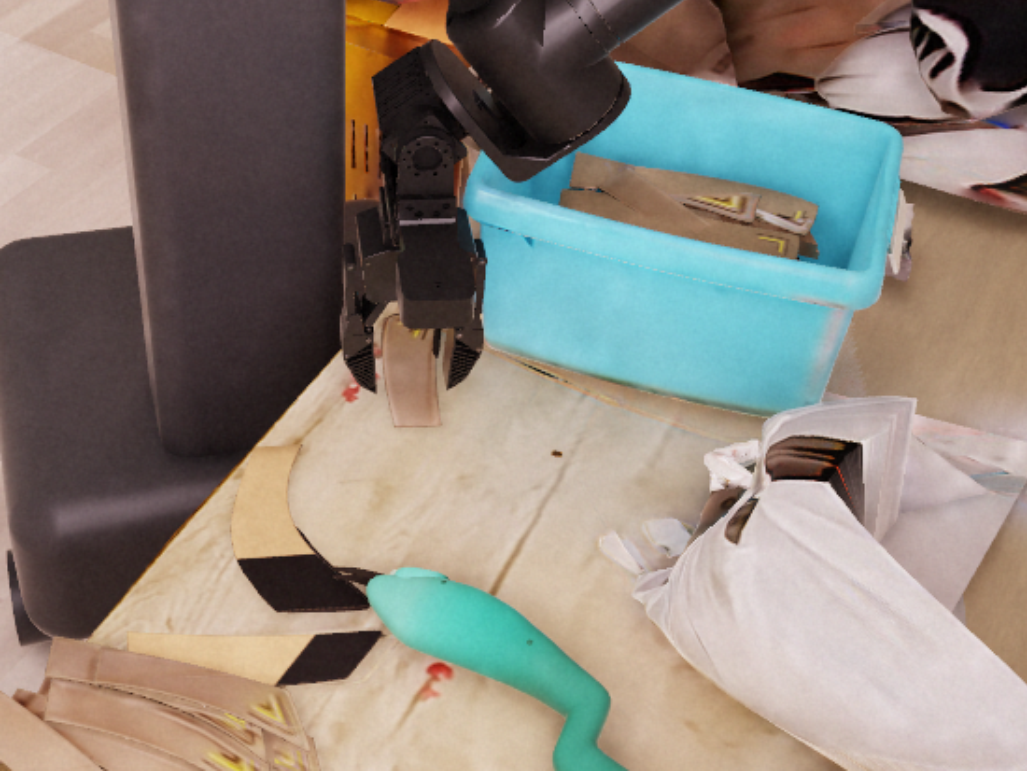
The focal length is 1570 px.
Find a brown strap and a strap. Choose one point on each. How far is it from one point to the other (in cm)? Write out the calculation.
Brown strap: at (409, 370), depth ≈ 123.6 cm
Strap: at (120, 758), depth ≈ 94.7 cm
Gap in the image plane ≈ 26.5 cm
Depth gap = 123.6 - 94.7 = 28.9 cm
Distance = √(gap in the image plane² + depth gap²) = √(26.5² + 28.9²) = 39.2 cm
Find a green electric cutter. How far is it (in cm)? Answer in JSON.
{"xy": [409, 607], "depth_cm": 102.1}
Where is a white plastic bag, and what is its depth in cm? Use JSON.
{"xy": [859, 503], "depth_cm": 105.7}
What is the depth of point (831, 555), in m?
0.976
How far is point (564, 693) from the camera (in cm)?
98.6
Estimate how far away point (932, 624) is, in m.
0.954
